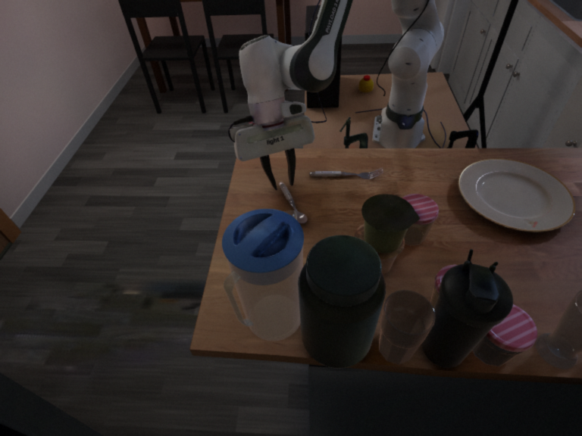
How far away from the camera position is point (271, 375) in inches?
60.81

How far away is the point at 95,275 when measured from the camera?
1.932 meters

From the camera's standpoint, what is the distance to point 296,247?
1.758ft

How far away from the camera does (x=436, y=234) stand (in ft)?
2.802

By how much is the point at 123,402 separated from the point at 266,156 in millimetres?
1237

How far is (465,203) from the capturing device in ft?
3.005

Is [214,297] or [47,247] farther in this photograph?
[47,247]

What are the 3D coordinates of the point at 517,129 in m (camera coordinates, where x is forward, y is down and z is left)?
(1.990, -0.478, -1.215)

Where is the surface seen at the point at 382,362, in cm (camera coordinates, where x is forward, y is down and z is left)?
(66.0, 25.7, -16.3)

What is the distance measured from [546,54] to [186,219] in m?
2.024

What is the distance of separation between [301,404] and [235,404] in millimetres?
265

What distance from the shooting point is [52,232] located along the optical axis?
2.159 metres

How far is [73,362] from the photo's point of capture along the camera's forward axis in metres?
1.618

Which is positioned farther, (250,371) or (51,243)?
(51,243)

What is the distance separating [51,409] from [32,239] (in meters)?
1.596

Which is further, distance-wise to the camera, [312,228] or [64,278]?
[64,278]

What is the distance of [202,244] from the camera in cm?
204.8
